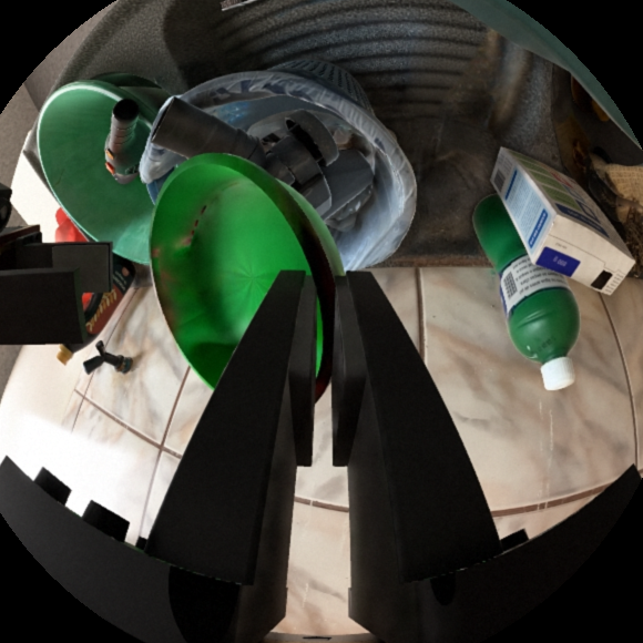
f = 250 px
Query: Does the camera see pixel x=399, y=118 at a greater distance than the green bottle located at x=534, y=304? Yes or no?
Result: Yes.
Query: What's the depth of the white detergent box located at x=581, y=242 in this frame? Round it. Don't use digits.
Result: Thirteen centimetres.
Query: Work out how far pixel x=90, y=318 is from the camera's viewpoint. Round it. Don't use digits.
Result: Forty-two centimetres.
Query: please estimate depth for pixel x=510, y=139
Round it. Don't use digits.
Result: Twenty centimetres.
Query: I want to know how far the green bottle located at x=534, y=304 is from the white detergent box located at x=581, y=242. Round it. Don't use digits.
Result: Eight centimetres.
